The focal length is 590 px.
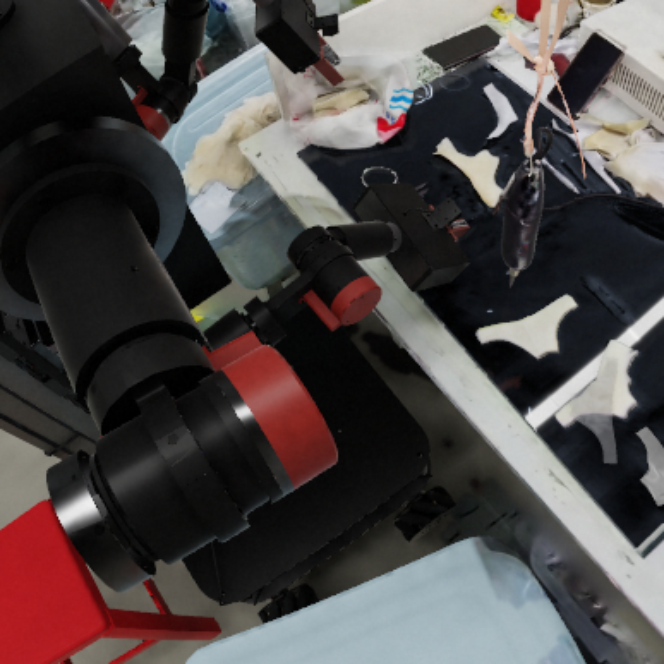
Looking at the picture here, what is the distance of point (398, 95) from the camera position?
922mm

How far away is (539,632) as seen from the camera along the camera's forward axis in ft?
2.367

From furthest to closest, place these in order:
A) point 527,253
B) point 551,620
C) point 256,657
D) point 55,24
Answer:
point 256,657
point 551,620
point 527,253
point 55,24

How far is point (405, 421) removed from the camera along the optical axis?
124.8 cm

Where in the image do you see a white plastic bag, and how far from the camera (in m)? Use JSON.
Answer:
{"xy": [385, 93], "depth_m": 0.925}

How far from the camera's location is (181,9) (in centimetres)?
66.0

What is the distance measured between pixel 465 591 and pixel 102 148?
730 mm

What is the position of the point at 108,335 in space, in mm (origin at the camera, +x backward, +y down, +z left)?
(-294, 3, 116)

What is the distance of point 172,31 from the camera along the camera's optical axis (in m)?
0.696

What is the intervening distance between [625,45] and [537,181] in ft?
1.713

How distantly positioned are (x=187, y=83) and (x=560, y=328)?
2.113 ft

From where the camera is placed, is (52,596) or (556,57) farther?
(52,596)

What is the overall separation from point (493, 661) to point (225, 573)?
628 millimetres

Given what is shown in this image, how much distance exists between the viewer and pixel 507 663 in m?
0.718

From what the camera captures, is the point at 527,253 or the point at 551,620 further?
the point at 551,620

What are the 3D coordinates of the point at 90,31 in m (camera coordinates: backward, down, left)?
(-0.336, -0.192, 0.166)

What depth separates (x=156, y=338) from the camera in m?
0.301

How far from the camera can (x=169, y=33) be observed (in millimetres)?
702
